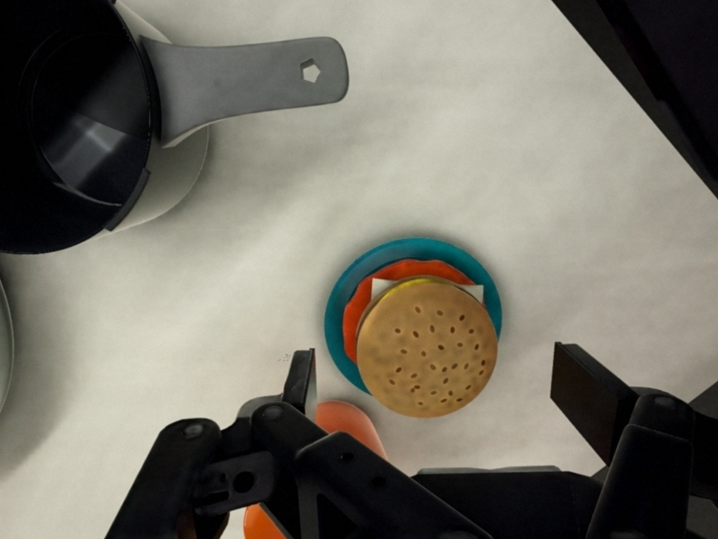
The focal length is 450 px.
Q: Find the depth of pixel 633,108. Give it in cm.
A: approximately 24.5 centimetres
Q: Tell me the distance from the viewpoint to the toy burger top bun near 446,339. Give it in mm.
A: approximately 200 millimetres
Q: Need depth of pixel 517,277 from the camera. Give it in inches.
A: approximately 10.4 inches
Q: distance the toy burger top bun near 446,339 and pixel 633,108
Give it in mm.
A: approximately 162 millimetres
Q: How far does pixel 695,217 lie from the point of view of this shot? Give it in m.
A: approximately 0.258 metres
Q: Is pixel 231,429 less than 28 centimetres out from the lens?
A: yes
